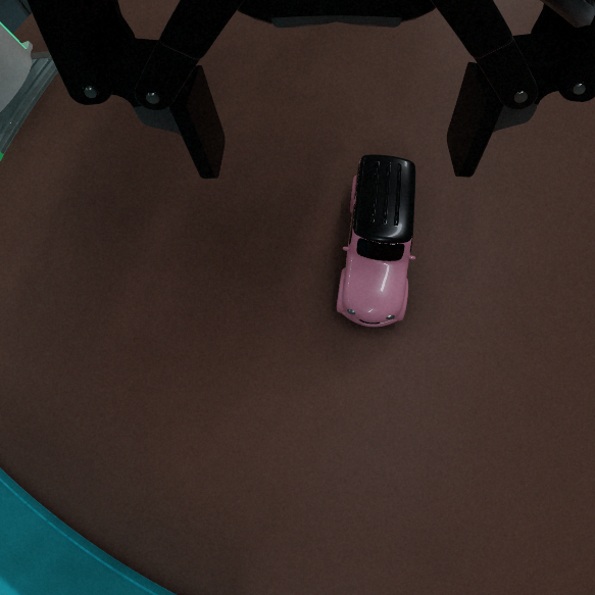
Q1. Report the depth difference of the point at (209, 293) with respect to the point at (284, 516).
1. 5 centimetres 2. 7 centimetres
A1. 1. 5 centimetres

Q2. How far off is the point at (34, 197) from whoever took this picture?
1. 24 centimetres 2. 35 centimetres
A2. 2. 35 centimetres

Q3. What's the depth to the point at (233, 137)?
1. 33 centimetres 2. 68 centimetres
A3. 1. 33 centimetres

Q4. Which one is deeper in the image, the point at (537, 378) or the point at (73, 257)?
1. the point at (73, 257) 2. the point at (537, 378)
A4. 1. the point at (73, 257)

